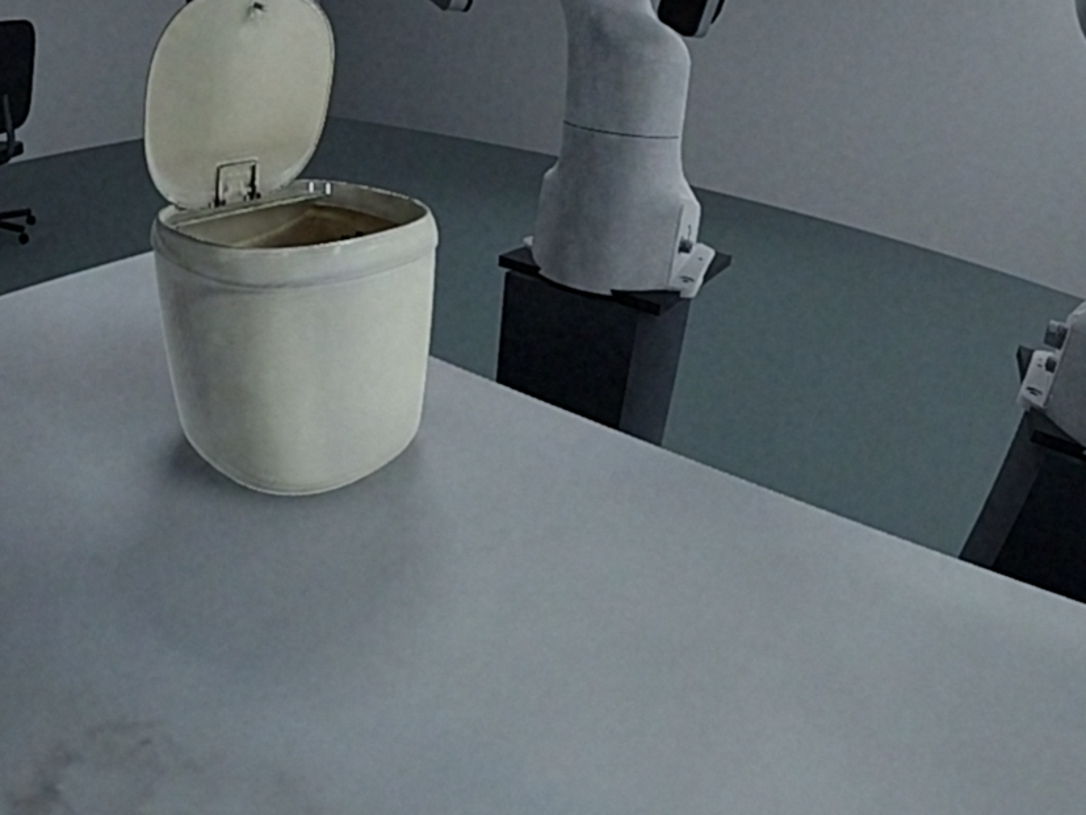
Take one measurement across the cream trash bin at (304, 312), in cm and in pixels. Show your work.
Actual span ≈ 13.3 cm
Edges: (153, 254), (433, 219)
Apparent span = √((433 − 153)² + (254 − 219)²) = 282 px
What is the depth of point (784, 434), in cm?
195.3
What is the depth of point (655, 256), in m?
0.619
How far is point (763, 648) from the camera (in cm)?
26.3
